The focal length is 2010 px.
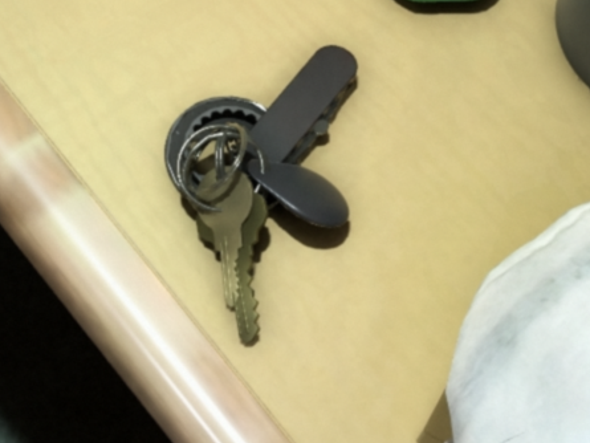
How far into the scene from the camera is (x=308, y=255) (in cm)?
68.5

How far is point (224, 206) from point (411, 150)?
7.8cm

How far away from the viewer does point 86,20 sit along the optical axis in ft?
2.33

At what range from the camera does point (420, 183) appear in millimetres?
705

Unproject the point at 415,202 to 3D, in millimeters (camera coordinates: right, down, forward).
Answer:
(42, -7, 701)

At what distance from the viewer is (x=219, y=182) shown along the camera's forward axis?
0.66 meters

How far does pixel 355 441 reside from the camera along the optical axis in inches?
25.96

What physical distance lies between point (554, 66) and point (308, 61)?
9.4cm

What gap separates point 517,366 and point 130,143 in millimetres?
179

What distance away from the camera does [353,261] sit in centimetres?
68.7

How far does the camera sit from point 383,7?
733 mm

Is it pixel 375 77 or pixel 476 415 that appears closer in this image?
pixel 476 415

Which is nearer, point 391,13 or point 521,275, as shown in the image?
point 521,275

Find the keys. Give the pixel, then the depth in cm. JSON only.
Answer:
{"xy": [231, 192], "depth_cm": 67.0}

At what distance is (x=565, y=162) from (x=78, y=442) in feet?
1.15

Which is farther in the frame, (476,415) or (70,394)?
(70,394)

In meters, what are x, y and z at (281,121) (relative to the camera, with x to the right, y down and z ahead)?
(-0.005, -0.035, 0.695)

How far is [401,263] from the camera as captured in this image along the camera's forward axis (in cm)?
69.0
